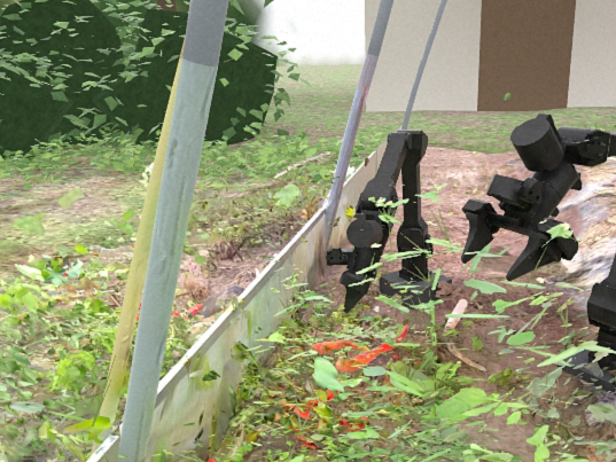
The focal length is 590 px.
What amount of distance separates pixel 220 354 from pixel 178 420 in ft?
0.499

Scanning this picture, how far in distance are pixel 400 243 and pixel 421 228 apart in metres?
0.071

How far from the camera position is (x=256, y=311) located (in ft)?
3.696

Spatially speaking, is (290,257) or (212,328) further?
(290,257)

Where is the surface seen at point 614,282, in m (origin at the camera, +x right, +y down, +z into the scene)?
(0.561, 0.095, 1.041)

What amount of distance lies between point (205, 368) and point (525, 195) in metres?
0.544

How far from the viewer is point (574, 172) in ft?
2.811

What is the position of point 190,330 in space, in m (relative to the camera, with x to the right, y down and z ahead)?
(-0.258, 0.221, 1.311)

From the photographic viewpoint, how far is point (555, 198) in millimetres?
849

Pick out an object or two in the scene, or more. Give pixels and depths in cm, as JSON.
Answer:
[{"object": "grey post", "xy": [358, 99], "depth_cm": 148.5}]

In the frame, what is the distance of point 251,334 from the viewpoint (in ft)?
3.651

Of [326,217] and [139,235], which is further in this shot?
[326,217]

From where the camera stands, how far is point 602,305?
3.404 feet

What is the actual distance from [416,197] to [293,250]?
0.355 meters

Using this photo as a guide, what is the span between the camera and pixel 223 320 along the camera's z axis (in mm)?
973

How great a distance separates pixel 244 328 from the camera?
107.3 cm

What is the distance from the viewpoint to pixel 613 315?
1025 millimetres

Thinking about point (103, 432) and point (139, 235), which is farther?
point (103, 432)
